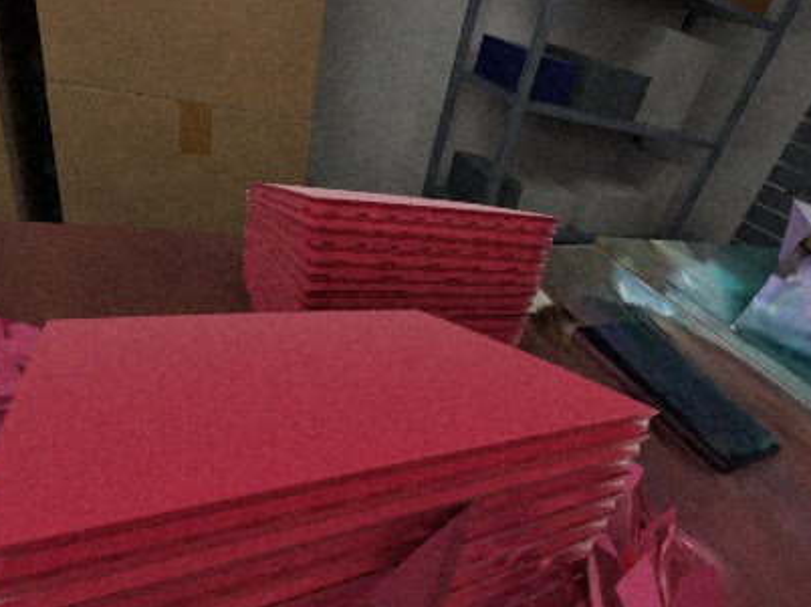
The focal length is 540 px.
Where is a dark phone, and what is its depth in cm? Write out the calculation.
Position in the image: (690, 406)
Opposite edges: (585, 326), (757, 463)
Size in pixels = sqrt((757 - 585)^2 + (463 - 326)^2) = 220 px
Actual size: about 15.7 cm
Depth = focal length * actual size / size in pixels = 540 * 15.7 / 220 = 38.5 cm
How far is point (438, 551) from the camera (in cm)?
11.8
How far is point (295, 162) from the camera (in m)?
1.282
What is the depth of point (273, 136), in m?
1.222
